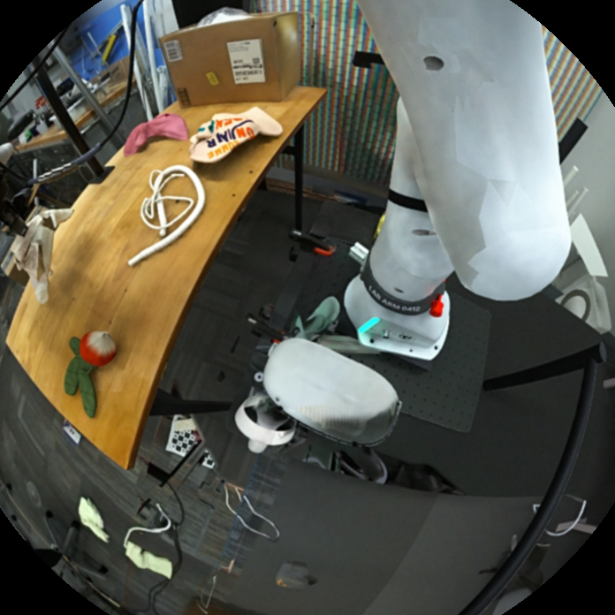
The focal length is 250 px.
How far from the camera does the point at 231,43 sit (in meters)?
0.413

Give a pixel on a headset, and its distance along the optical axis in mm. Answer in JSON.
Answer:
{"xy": [321, 375], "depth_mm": 266}

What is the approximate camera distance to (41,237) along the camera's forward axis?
27.2 cm

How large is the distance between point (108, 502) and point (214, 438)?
950mm

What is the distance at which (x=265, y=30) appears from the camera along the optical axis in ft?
1.253

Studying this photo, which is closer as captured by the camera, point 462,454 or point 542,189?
point 542,189

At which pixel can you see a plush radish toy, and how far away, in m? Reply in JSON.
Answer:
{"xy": [94, 354], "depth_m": 0.288}

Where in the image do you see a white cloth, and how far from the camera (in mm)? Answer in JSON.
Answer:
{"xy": [25, 249], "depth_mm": 261}

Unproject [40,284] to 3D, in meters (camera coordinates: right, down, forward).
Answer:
(-0.568, -0.046, 0.319)

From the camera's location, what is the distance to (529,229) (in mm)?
95

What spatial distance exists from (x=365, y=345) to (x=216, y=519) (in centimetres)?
123.9

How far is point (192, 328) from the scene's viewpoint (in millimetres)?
1262

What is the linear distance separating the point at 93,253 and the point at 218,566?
5.140ft

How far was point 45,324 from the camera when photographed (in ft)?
1.183

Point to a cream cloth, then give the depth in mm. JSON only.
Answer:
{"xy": [208, 141], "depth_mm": 445}

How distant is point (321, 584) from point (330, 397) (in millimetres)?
1470

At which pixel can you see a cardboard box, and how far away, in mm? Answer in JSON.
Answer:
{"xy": [266, 39], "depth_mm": 410}

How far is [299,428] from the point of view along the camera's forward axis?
454mm

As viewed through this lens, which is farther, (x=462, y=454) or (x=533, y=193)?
(x=462, y=454)

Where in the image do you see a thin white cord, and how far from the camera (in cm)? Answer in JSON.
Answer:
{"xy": [147, 201], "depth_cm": 43.2}

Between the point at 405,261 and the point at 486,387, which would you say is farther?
the point at 486,387

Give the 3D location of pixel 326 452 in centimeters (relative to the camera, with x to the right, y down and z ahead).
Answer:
(3.7, 28.4, 43.7)

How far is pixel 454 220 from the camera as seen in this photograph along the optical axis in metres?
0.133
